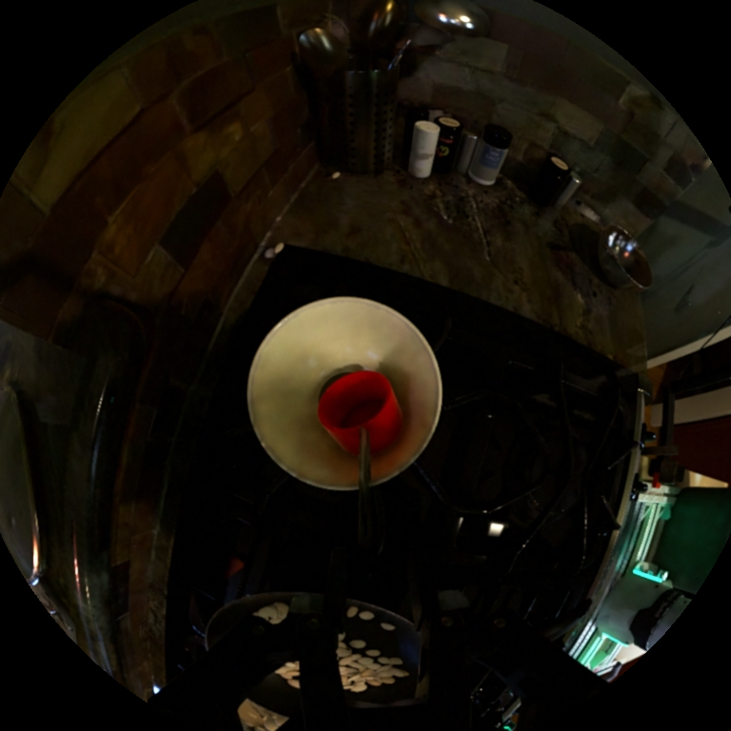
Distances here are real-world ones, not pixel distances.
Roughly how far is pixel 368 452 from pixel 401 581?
164mm

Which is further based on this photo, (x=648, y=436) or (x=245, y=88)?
(x=648, y=436)

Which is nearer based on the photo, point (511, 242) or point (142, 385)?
point (142, 385)

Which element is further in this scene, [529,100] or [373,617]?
[529,100]

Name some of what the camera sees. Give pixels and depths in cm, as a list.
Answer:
- stove grate (484, 393): 22.2 cm
- red measuring cup (351, 425): 20.4 cm
- spoon (325, 61): 17.7 cm

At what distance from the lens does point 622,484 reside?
0.803 feet

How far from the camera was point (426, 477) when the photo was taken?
206 mm

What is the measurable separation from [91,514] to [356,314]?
0.755ft

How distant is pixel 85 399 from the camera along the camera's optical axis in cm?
10.5

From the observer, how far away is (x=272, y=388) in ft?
0.587

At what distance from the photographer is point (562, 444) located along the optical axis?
9.31 inches

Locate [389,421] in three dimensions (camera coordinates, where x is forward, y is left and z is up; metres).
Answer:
(0.171, -0.015, -0.035)

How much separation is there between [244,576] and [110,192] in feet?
1.058

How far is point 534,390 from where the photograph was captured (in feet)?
0.912

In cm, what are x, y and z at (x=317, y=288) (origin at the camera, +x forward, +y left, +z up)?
(27.4, 4.9, 7.9)

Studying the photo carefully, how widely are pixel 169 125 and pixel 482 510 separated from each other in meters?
0.406

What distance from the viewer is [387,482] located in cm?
25.5

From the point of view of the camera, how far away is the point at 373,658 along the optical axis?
0.156 metres
